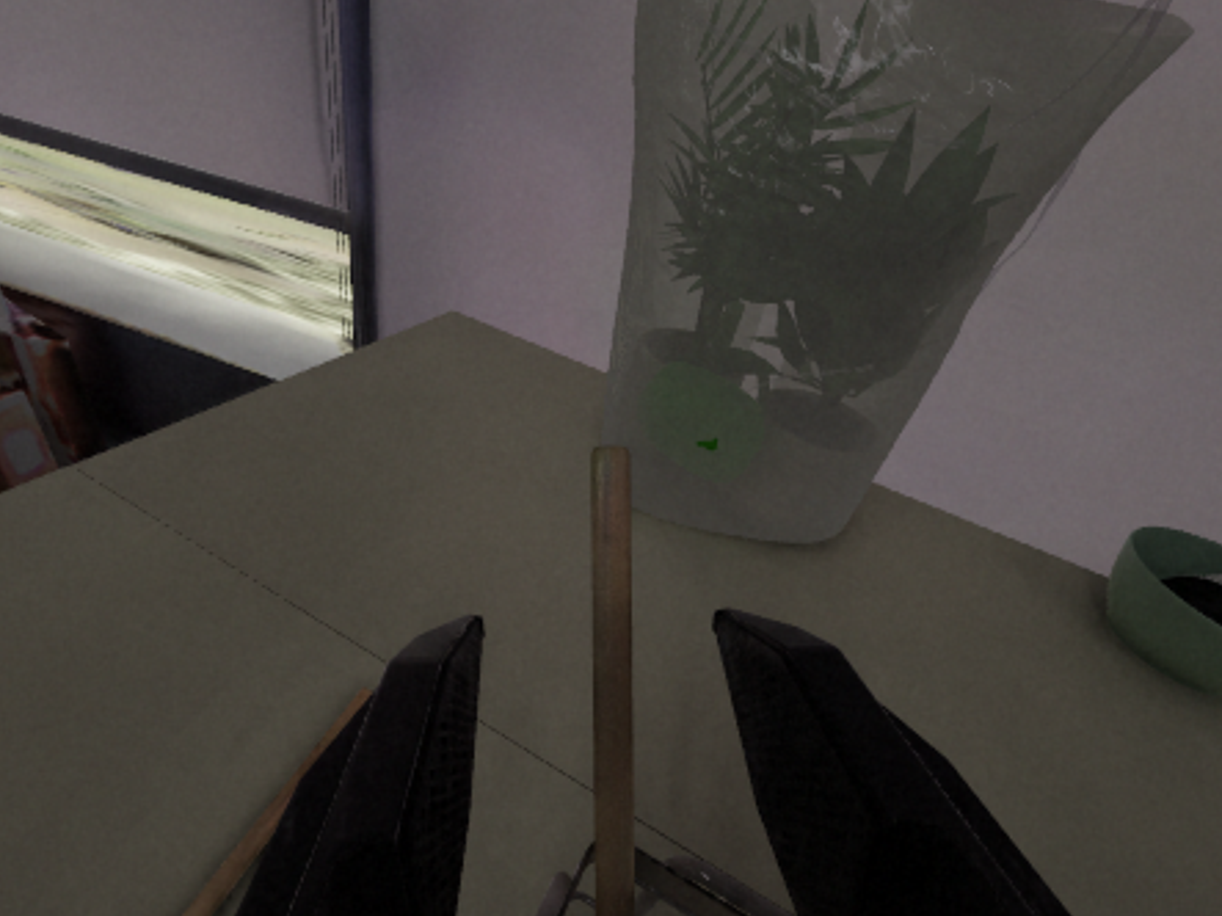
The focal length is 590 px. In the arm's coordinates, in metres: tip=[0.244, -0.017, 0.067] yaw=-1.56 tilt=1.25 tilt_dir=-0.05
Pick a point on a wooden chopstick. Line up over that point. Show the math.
Wooden chopstick: pixel (611, 528)
Going straight down, the gripper lands at: (595, 656)
Error right in the picture ≈ -0.001 m
Error up in the picture ≈ 0.014 m
Picture right, in the arm's axes = (cos(yaw), sin(yaw)) = (cos(-1.56), sin(-1.56)) = (0.011, -1.000)
Picture up, in the arm's axes = (-sin(yaw), cos(yaw)) = (1.000, 0.011)
Move = error right × picture right + error up × picture up = -0.001 × (0.011, -1.000) + 0.014 × (1.000, 0.011) = (0.014, 0.001) m
Target = tip + move = (0.244, -0.017) + (0.014, 0.001) = (0.258, -0.016) m
Length of the move = √(0.014² + 0.001²) = 0.014 m
Lined up to begin with (within 0.02 m)? 0.014 < 0.02, so yes
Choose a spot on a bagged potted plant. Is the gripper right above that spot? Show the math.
Bagged potted plant: pixel (751, 213)
Going straight down, the gripper lands at: (595, 656)
Error right in the picture ≈ 0.083 m
Error up in the picture ≈ 0.230 m
Picture right, in the arm's axes = (cos(yaw), sin(yaw)) = (cos(-1.56), sin(-1.56)) = (0.011, -1.000)
Picture up, in the arm's axes = (-sin(yaw), cos(yaw)) = (1.000, 0.011)
Move = error right × picture right + error up × picture up = 0.083 × (0.011, -1.000) + 0.230 × (1.000, 0.011) = (0.231, -0.080) m
Target = tip + move = (0.244, -0.017) + (0.231, -0.080) = (0.475, -0.097) m
Length of the move = √(0.231² + (-0.080)²) = 0.244 m
Lined up (within 0.02 m)? 0.244 ≥ 0.02, so no
